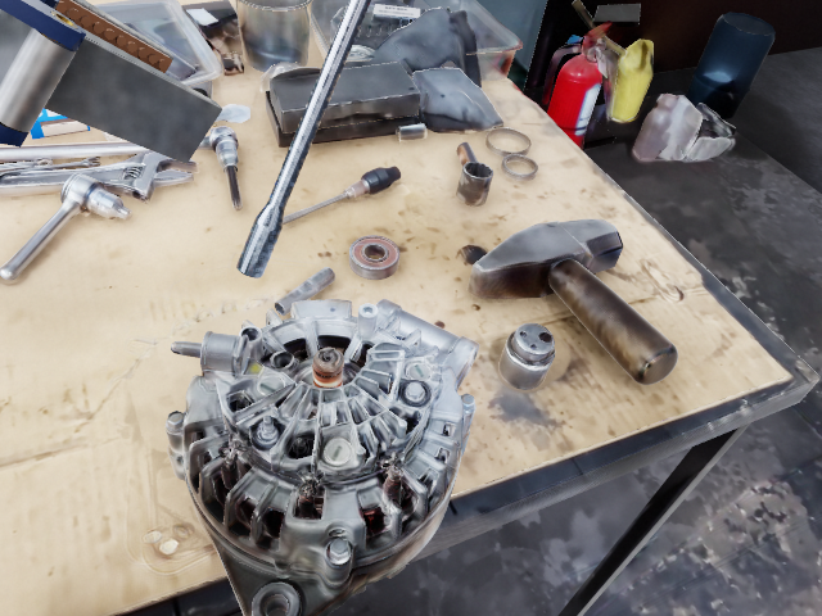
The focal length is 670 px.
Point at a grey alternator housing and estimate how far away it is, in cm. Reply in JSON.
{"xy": [376, 415], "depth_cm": 25.5}
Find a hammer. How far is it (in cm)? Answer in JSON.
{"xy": [552, 247], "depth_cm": 51.1}
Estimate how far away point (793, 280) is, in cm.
166.1
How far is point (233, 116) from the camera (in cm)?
64.8
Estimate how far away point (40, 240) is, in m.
0.488
